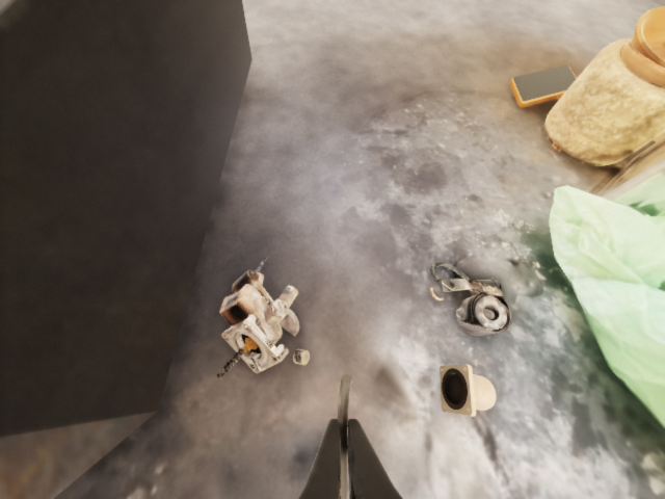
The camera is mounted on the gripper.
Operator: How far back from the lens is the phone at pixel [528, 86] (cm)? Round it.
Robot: around 52 cm
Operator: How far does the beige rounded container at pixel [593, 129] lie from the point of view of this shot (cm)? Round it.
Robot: around 41 cm
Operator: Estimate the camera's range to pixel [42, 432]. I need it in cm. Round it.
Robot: around 13 cm
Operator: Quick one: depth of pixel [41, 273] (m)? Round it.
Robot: around 0.12 m
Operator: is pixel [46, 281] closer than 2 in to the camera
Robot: nope
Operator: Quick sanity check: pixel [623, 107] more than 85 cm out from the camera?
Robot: nope
